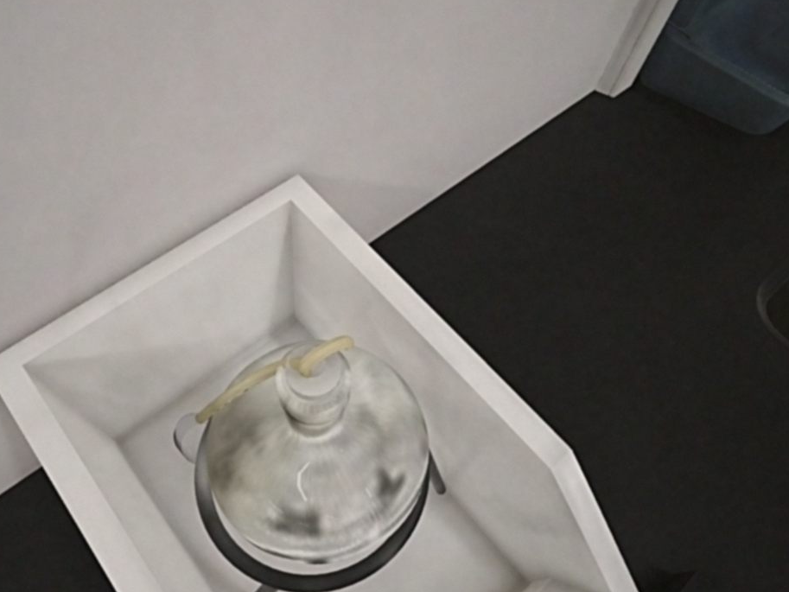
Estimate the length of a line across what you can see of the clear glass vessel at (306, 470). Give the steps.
Real span ~ 6.7 cm
Edge pixels: (233, 526), (412, 392)
Span in pixels = sqrt((412 - 233)**2 + (526 - 392)**2) = 224 px
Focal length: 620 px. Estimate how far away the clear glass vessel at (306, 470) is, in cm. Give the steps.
Depth = focal length * real span / span in pixels = 620 * 6.7 / 224 = 18.5 cm
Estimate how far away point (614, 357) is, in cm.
37.3
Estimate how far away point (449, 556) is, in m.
0.314
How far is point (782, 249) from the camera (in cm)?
41.4
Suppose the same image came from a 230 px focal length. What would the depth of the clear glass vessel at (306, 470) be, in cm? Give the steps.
Depth = focal length * real span / span in pixels = 230 * 6.7 / 224 = 6.9 cm
